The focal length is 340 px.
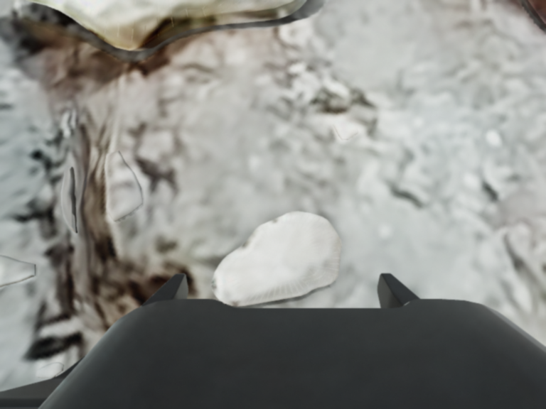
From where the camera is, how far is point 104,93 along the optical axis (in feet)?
0.760

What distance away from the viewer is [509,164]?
0.728ft

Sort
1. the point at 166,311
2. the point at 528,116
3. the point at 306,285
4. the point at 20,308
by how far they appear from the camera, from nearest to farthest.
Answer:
the point at 166,311
the point at 306,285
the point at 20,308
the point at 528,116

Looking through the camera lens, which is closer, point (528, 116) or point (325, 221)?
point (325, 221)

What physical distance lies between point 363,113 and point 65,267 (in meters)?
0.224

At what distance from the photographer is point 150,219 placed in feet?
0.635

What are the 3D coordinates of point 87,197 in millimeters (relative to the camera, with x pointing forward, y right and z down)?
(202, -111, -4)

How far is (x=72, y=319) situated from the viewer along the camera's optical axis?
8.19 inches

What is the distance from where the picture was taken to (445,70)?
24.2cm

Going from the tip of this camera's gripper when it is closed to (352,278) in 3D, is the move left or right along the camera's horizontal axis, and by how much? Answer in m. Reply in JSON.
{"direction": "right", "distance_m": 0.042}

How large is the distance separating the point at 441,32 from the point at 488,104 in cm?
6.3

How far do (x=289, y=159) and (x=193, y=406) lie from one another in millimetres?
208

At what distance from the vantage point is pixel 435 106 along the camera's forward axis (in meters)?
0.231

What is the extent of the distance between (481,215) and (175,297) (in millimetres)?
189

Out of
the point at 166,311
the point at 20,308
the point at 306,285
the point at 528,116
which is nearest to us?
the point at 166,311

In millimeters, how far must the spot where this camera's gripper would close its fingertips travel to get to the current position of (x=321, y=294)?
58

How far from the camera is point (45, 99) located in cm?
25.1

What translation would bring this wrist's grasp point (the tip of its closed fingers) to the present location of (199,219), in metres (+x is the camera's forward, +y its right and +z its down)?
(0.052, -0.047, -0.025)

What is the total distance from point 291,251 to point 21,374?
17.5 centimetres

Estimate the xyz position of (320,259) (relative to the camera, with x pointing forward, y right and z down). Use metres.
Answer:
(0.193, 0.028, 0.032)

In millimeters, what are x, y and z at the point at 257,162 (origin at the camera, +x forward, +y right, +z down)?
(219, -10, -28)

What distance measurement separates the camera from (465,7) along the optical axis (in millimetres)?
246

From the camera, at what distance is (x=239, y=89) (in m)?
0.226

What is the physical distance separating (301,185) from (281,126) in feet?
0.139

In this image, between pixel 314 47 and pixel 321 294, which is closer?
pixel 321 294

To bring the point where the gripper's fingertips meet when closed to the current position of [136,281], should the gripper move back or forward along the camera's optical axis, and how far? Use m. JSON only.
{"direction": "forward", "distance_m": 0.042}

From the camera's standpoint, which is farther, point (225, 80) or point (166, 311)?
point (225, 80)
